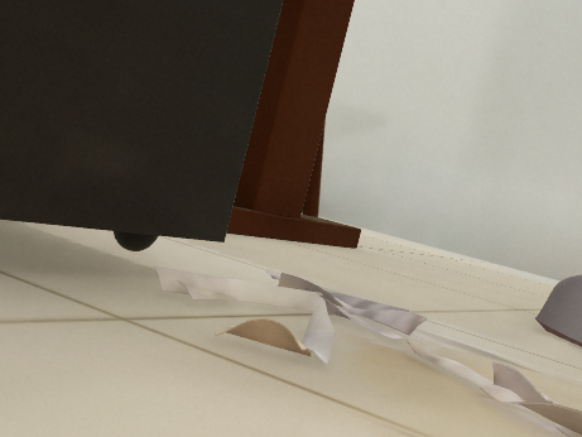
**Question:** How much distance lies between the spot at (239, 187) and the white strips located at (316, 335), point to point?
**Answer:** 86.1 centimeters

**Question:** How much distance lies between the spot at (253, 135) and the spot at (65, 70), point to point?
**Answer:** 94.3 centimeters

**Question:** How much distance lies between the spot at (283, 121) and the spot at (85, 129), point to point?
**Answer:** 93.1 centimeters

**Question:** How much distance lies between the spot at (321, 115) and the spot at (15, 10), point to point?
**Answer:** 110.3 centimeters

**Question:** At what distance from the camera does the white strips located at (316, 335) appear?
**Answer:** 61.3 centimeters

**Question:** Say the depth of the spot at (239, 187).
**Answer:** 145.8 centimeters

